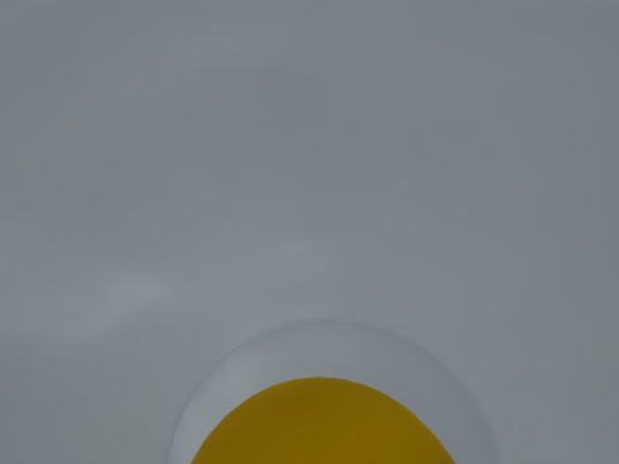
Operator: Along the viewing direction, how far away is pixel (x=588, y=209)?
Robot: approximately 9.5 cm
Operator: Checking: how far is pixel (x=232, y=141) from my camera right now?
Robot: approximately 9.7 cm
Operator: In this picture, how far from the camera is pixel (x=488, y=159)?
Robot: approximately 9.6 cm
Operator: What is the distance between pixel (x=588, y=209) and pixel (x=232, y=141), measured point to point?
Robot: approximately 5.9 cm
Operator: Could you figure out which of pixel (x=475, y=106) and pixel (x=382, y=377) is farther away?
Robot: pixel (x=382, y=377)
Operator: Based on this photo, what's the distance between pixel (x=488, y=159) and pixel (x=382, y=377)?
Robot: approximately 6.1 cm
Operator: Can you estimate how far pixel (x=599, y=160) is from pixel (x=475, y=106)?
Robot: approximately 2.0 cm
